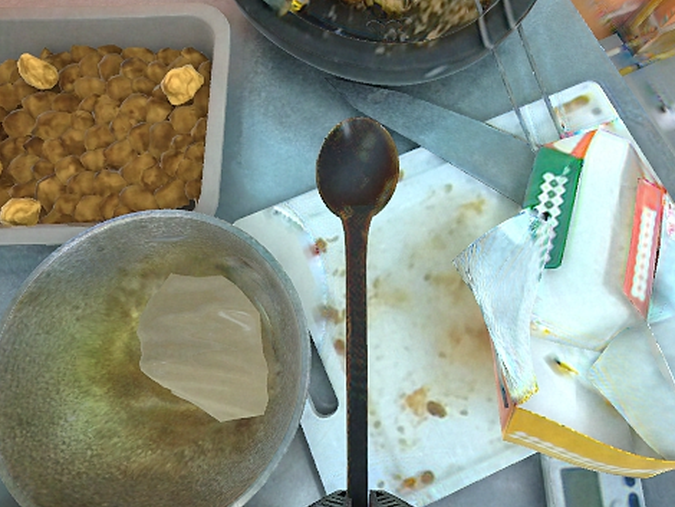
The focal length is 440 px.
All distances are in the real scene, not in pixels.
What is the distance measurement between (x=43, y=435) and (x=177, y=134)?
23.5 cm

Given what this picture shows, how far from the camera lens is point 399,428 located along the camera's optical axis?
0.33 m

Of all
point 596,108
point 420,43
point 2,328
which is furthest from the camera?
point 596,108

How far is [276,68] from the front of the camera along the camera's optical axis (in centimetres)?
39.9

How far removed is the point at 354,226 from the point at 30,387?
10.40 inches

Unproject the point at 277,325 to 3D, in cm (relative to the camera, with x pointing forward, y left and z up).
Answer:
(33.7, 4.4, -5.3)

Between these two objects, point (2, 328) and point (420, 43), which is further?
point (420, 43)

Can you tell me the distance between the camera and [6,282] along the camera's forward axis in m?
0.38

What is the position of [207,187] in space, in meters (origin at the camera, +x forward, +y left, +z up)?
(0.331, 0.096, 0.050)

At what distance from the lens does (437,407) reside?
32.6 cm

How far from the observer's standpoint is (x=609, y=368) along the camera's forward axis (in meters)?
0.29

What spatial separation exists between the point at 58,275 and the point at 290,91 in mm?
234

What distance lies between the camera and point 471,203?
35.2cm

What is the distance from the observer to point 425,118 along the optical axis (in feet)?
1.21

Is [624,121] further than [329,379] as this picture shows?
Yes

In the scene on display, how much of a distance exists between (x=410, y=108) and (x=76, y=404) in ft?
1.12

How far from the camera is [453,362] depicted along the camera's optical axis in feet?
1.08
